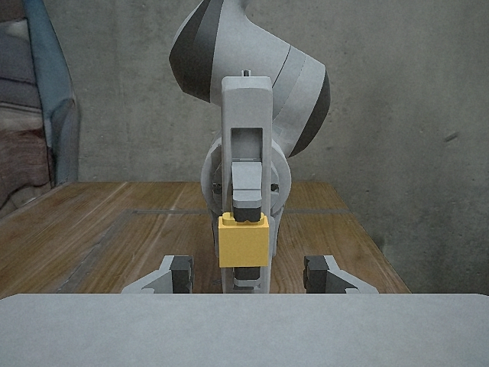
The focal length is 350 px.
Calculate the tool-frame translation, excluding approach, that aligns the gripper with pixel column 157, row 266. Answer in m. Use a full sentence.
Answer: To center pixel column 157, row 266 on the tool axis, the gripper moves 0.139 m to the left and 0.188 m down.
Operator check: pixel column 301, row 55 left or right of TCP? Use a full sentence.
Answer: Pixel column 301, row 55 is positioned to the gripper's right.
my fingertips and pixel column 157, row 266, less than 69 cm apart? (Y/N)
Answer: Y.
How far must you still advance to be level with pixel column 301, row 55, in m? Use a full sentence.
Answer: In the pointing direction, the distance still to close between the jaws and pixel column 301, row 55 is 0.227 m.
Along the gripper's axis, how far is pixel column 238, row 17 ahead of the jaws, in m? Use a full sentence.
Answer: Counting only the direction the gripper points, pixel column 238, row 17 is ahead of the jaw tips by 0.219 m.
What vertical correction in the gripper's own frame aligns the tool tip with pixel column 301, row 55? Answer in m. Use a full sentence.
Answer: The up/down offset of pixel column 301, row 55 from the tool axis, in gripper coordinates, is 0.118 m up.
